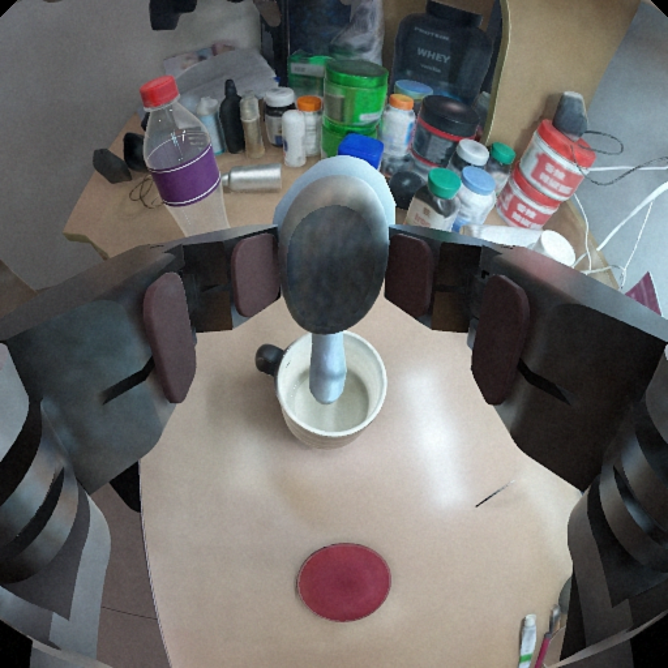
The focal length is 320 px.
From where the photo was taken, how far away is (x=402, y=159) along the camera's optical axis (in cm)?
46.6

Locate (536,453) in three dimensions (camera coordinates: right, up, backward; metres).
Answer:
(0.044, -0.026, -0.056)

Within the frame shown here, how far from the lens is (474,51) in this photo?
0.366 meters

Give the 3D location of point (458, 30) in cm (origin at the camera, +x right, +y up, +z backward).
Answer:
(21.8, 53.0, -34.0)

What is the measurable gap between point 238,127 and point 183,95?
8.31 inches

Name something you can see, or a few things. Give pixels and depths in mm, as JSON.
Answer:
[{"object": "black bottle", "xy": [232, 123], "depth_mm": 444}, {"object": "red round coaster", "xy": [328, 585], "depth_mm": 248}, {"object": "white rounded cylinder", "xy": [298, 125], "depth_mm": 416}, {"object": "clear bottle", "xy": [193, 195], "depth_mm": 261}, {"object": "light blue hairbrush", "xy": [311, 253], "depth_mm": 122}]

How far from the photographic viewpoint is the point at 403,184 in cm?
43.1

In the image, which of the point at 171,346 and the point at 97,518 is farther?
the point at 171,346

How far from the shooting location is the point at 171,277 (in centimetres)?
6.7

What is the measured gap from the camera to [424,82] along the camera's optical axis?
0.451 m

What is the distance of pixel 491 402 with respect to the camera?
68mm

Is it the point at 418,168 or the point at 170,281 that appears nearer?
the point at 170,281

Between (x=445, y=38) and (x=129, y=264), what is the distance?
24.53 inches

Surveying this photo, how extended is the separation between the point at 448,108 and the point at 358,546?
597 mm

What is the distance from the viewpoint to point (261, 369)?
302mm

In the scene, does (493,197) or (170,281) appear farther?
(493,197)

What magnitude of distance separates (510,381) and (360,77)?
0.443 m

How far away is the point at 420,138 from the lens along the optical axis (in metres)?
0.432
